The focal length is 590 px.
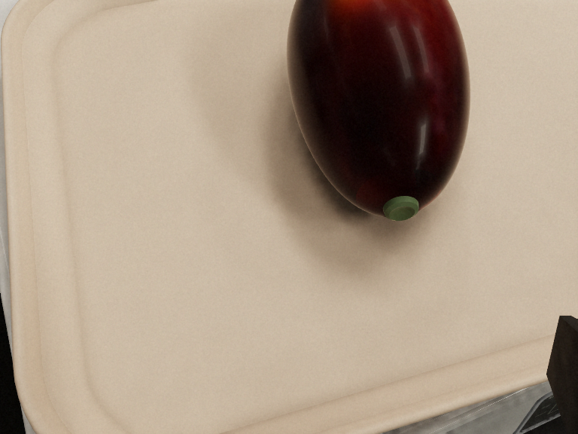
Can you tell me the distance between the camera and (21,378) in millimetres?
174

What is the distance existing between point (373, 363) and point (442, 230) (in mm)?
60

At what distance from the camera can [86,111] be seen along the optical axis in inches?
10.04

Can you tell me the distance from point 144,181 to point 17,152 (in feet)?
0.158

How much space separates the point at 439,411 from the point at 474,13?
0.673ft

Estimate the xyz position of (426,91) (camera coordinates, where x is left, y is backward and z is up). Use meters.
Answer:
(-0.044, -0.187, 0.040)

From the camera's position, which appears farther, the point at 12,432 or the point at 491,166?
the point at 12,432

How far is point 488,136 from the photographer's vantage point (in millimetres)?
248

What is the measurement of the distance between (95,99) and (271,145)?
0.082 metres

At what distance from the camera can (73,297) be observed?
0.675 feet

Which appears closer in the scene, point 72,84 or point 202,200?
point 202,200

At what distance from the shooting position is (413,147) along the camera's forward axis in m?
0.185

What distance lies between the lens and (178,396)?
18.8 centimetres

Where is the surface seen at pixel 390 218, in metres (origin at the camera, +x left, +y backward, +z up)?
(-0.034, -0.196, 0.000)

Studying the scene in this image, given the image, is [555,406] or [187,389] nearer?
[187,389]

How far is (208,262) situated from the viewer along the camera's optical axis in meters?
0.215

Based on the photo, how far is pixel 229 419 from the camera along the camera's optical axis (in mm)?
184
